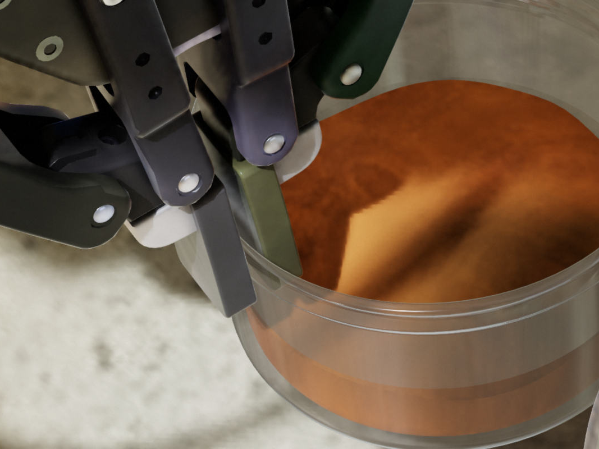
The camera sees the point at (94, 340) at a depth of 588 mm.
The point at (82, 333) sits 590 mm from the camera.
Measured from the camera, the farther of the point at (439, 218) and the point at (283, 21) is the point at (439, 218).
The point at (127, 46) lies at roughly 446 mm from the camera.
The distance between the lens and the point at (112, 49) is 445 mm.
